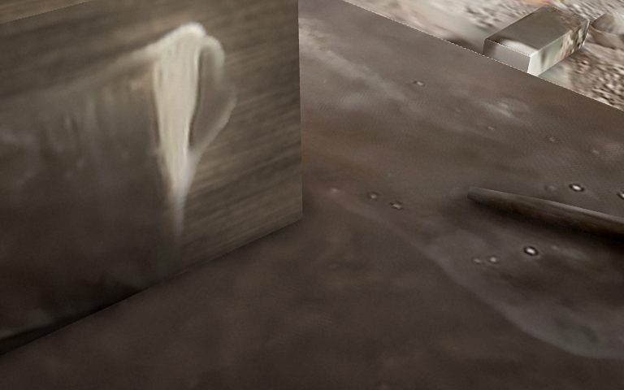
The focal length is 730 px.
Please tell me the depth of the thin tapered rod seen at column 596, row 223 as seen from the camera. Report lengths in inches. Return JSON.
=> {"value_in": 14.0}
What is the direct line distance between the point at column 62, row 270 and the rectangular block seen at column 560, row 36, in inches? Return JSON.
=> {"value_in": 16.3}
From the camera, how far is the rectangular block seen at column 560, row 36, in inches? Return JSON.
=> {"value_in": 21.9}
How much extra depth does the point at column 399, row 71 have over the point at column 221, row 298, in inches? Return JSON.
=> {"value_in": 6.4}
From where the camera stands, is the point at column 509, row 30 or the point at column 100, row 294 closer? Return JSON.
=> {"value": "point at column 100, row 294"}
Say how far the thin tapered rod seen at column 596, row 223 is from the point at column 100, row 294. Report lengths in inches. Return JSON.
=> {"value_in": 9.2}
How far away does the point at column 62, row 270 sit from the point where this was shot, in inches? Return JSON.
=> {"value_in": 11.9}
